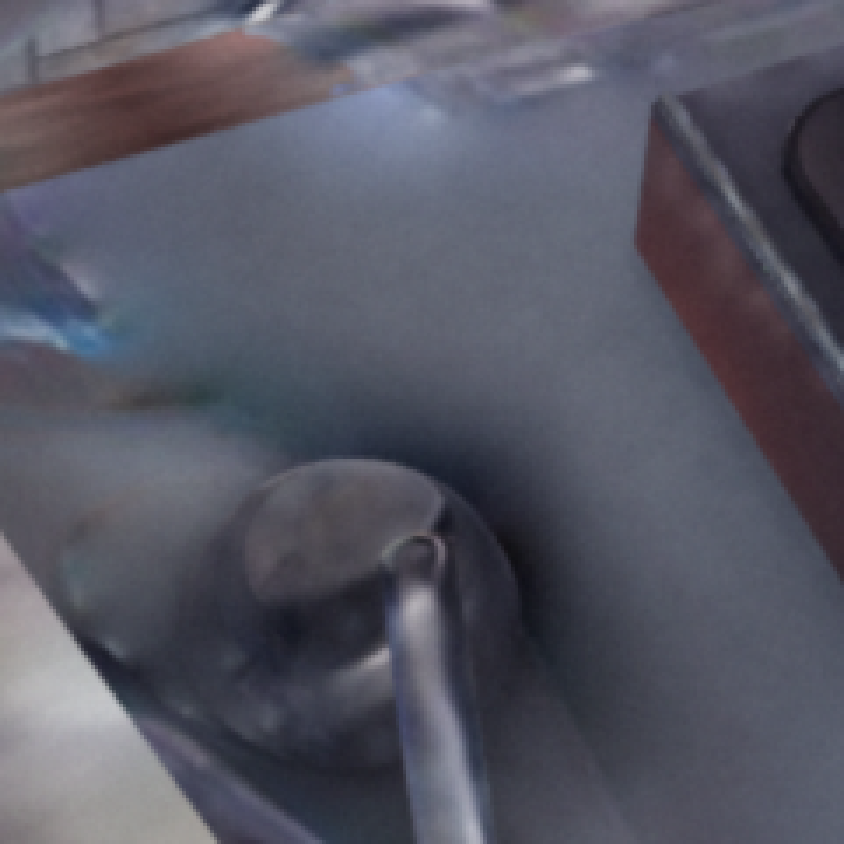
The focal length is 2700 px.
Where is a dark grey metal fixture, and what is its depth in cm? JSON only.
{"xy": [376, 586], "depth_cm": 83.1}
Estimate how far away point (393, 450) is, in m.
0.929
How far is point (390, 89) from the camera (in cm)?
104.1
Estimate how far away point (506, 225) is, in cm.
100.1
